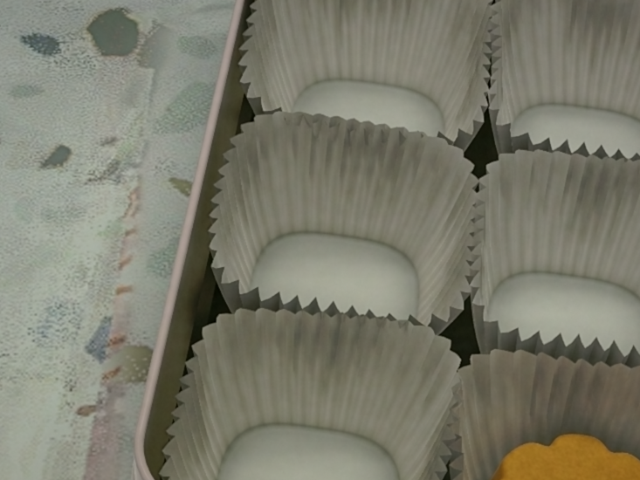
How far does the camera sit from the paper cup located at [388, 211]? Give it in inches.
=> 15.2
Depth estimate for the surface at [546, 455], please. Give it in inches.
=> 13.4
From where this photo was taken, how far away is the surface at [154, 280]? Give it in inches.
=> 15.3
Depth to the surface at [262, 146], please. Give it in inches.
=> 14.8
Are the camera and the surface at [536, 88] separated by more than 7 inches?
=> yes
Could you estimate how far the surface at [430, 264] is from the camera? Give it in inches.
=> 15.1
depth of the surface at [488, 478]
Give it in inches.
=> 14.0
